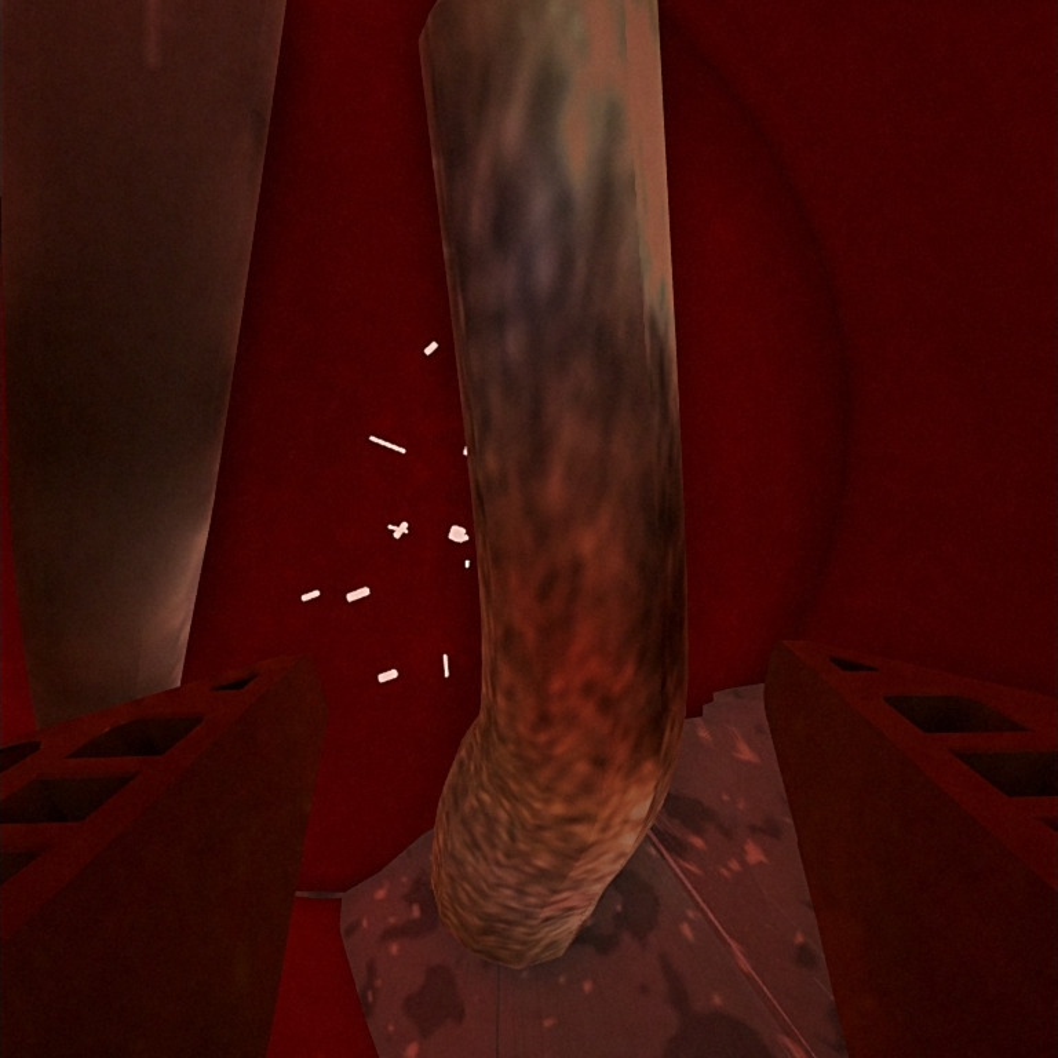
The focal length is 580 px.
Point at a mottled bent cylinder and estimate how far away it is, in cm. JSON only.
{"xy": [528, 287], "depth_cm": 7.7}
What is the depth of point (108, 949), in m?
0.05
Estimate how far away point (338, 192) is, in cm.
10.0
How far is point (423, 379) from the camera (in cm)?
11.3
